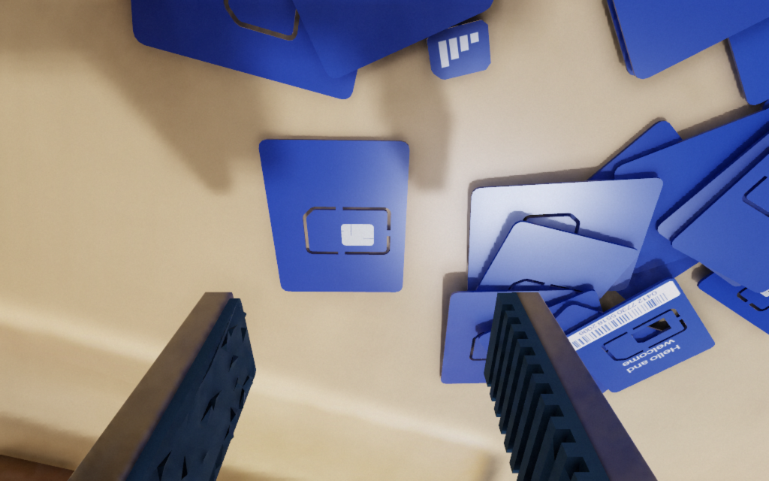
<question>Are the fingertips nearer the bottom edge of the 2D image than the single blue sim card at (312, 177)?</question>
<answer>yes</answer>
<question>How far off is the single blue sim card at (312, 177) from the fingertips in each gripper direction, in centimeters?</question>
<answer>left by 1.9 cm / up by 2.2 cm / forward by 4.5 cm</answer>
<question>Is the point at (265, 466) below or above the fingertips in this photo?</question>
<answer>below</answer>
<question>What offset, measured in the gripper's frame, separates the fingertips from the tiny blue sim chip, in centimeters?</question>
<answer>right by 2.2 cm / up by 5.8 cm / forward by 4.2 cm</answer>
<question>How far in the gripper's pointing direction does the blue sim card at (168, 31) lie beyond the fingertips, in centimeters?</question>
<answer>about 4.2 cm</answer>
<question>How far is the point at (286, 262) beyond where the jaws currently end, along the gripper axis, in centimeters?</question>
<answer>about 4.6 cm</answer>
